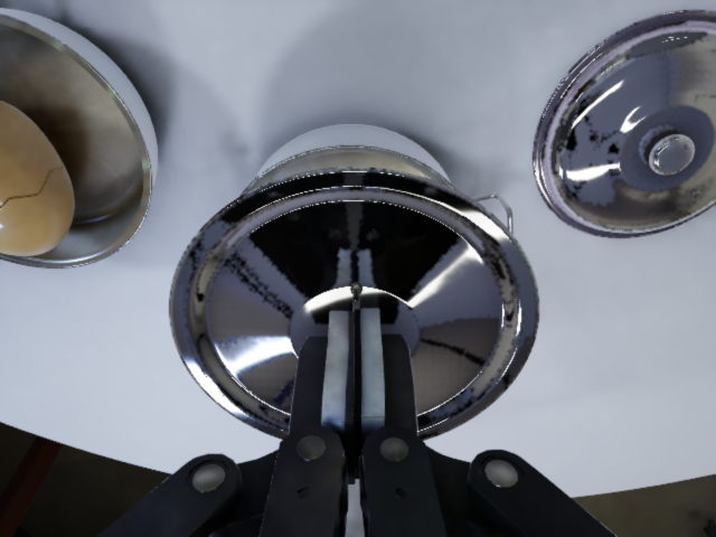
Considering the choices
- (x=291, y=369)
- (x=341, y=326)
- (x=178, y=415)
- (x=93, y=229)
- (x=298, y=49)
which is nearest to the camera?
(x=341, y=326)

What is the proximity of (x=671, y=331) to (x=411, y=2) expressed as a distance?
211 mm

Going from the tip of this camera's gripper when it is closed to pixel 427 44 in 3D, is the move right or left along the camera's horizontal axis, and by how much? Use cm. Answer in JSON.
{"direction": "right", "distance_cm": 2.6}

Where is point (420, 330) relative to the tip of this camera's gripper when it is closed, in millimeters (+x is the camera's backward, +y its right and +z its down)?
(-3, 18, 0)

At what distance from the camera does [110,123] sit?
0.705 ft

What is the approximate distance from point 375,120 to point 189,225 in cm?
9.6

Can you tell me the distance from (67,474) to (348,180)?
1.803 meters

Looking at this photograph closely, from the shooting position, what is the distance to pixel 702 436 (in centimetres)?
32.9

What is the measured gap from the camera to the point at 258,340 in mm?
150

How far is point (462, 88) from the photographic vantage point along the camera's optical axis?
0.682 ft

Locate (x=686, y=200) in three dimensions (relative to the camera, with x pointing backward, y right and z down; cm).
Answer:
(-22.4, 13.6, -2.8)

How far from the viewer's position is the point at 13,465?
5.123ft

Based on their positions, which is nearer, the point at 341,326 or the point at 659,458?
the point at 341,326

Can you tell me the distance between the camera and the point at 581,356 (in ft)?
0.952

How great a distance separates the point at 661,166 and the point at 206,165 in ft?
0.589

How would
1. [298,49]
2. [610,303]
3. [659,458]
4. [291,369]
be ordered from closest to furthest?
[291,369]
[298,49]
[610,303]
[659,458]

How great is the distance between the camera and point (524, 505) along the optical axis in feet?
0.296

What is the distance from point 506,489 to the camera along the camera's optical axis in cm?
9.3

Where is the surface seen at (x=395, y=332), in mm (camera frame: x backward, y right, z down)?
(-147, 10, 17)

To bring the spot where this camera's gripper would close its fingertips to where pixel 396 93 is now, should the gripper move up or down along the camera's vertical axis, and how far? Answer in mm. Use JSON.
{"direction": "up", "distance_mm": 84}

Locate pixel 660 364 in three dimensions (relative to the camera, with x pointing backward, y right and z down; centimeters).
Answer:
(-29.4, 16.4, 5.2)

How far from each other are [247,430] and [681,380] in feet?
0.820

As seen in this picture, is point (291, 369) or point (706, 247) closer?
point (291, 369)

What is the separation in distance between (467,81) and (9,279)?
0.752 ft

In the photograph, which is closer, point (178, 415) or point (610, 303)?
point (610, 303)

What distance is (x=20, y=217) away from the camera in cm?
19.3

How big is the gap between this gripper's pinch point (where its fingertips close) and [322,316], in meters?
0.010
